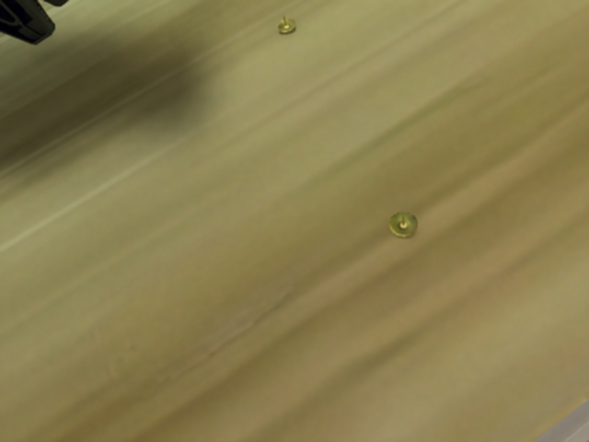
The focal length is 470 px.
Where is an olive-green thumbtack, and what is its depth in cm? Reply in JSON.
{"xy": [404, 225], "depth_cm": 17.3}
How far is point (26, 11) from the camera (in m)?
0.179
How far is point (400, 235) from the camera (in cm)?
17.1
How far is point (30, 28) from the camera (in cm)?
18.9
